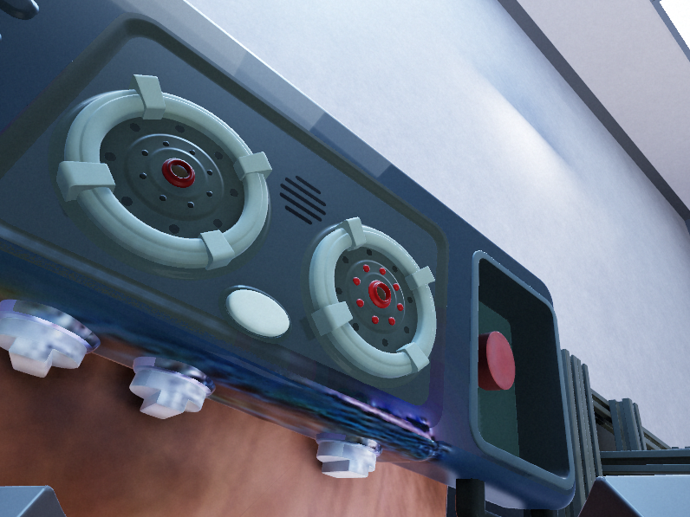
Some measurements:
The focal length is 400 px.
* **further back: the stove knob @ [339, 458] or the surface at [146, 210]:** the stove knob @ [339, 458]
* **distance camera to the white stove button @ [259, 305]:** 6 in
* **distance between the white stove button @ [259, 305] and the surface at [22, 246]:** 3 in
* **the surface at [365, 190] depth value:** 10 in
